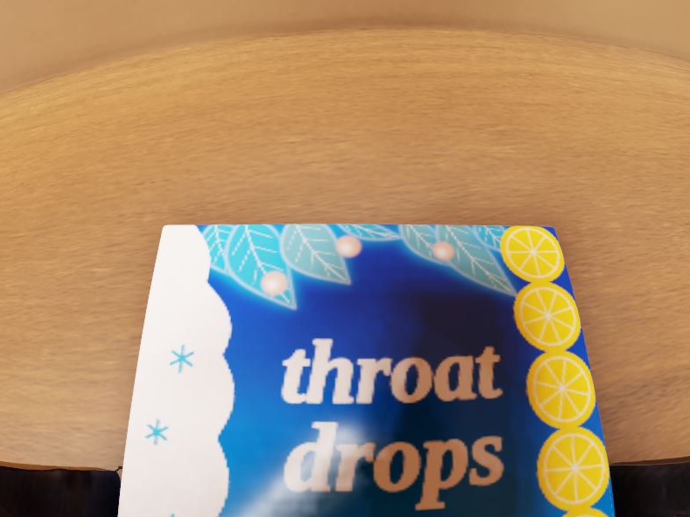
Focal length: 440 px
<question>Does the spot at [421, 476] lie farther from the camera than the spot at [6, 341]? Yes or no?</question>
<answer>No</answer>
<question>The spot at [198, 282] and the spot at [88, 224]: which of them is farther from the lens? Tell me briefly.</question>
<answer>Probably the spot at [88, 224].</answer>
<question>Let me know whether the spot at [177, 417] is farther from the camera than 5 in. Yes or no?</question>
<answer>No</answer>
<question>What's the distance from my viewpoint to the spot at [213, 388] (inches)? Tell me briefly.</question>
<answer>2.6 in or so.</answer>
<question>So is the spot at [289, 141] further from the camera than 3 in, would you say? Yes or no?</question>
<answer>Yes</answer>
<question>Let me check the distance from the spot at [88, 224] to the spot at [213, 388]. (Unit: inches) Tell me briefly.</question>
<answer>Close to 3.3 in.</answer>
